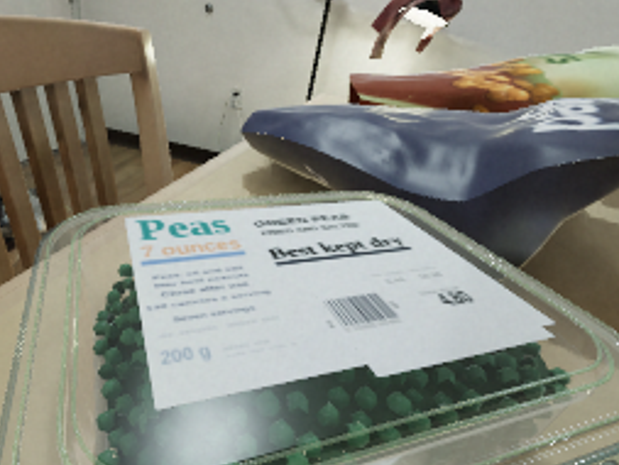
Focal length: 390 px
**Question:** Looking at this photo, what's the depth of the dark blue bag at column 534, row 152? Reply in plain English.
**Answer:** Roughly 23 cm from the viewpoint.

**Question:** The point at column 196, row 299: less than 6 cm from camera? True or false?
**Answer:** false

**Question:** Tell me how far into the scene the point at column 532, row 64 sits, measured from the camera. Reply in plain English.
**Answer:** About 48 cm.

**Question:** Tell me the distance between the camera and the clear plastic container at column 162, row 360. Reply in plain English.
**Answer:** Close to 9 cm.

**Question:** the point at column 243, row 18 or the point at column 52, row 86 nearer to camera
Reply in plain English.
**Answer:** The point at column 52, row 86 is closest.

